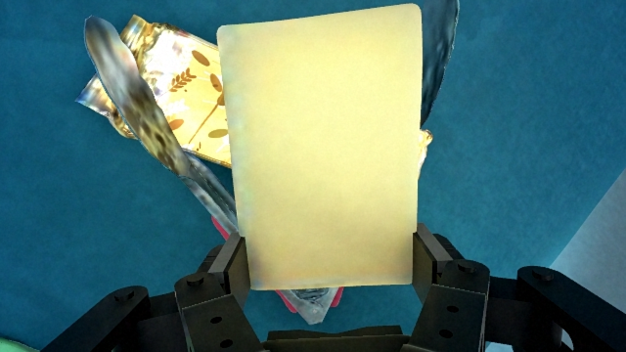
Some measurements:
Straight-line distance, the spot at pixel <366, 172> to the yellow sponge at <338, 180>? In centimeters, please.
Around 1.0 centimeters

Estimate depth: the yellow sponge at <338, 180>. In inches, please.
Around 5.2 inches

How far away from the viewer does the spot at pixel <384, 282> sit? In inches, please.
Around 5.6 inches

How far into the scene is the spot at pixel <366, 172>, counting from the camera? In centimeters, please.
Around 13.1 centimeters

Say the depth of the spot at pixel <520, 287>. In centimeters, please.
Around 9.9 centimeters

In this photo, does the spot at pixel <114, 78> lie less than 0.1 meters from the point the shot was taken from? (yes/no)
No

